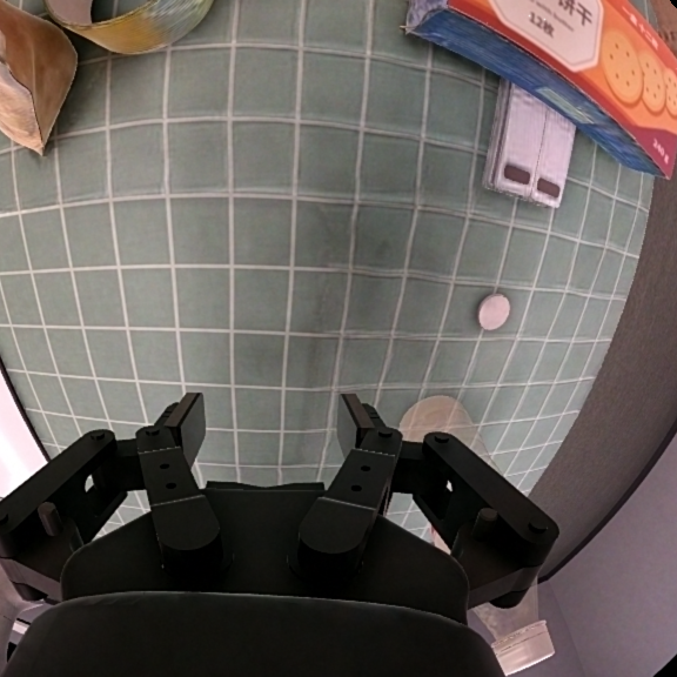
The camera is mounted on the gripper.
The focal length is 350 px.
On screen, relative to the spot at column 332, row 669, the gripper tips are higher.
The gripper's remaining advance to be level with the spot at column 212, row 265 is 0.08m.
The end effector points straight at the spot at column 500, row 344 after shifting 0.19m to the right and 0.01m up.
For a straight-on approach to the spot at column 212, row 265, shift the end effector 0.04m to the left and 0.07m up.
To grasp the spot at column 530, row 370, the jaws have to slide right.
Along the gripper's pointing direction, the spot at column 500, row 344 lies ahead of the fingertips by 0.10m.
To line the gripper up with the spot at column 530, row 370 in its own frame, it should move 0.23m to the right and 0.02m down.
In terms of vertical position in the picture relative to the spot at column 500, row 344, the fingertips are further down.
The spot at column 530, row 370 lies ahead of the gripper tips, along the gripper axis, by 0.11m.
